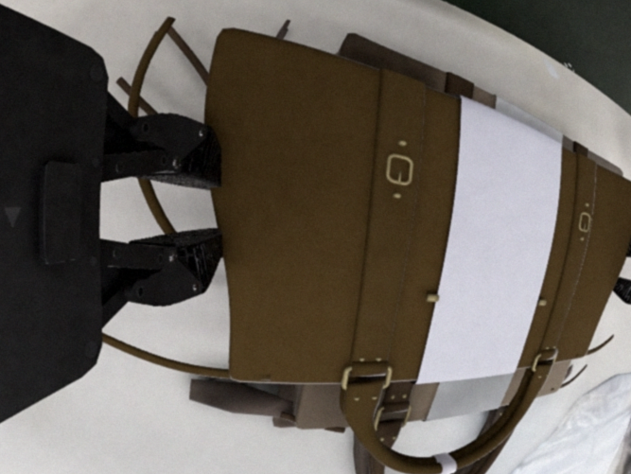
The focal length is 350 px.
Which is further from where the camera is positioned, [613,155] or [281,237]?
[613,155]

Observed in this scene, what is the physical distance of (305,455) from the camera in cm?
33.1

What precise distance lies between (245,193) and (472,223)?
0.499 feet

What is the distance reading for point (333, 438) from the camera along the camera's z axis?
0.339 metres

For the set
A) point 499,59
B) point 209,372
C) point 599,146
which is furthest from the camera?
point 599,146

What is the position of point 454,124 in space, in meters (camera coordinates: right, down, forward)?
(0.092, -0.076, 0.211)

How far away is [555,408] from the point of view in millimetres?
459

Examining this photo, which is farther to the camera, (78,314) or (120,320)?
(120,320)

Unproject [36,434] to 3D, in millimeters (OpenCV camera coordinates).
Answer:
(-308, 207, 247)

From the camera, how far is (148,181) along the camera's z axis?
0.196m

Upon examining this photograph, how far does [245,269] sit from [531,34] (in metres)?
1.862

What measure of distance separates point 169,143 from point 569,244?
31.7cm

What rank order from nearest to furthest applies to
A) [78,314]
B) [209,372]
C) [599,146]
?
1. [78,314]
2. [209,372]
3. [599,146]

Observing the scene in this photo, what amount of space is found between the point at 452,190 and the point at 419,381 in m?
0.147

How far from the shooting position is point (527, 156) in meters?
0.226

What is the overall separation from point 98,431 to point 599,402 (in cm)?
87.4

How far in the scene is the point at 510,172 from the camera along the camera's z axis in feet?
0.734

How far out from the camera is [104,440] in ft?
0.887

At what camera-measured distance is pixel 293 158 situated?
0.609ft

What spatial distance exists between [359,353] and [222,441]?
0.653 feet

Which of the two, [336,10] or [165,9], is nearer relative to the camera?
[165,9]

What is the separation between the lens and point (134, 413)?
279 mm

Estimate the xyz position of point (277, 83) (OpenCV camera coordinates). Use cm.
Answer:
(-2.1, -8.3, 17.5)
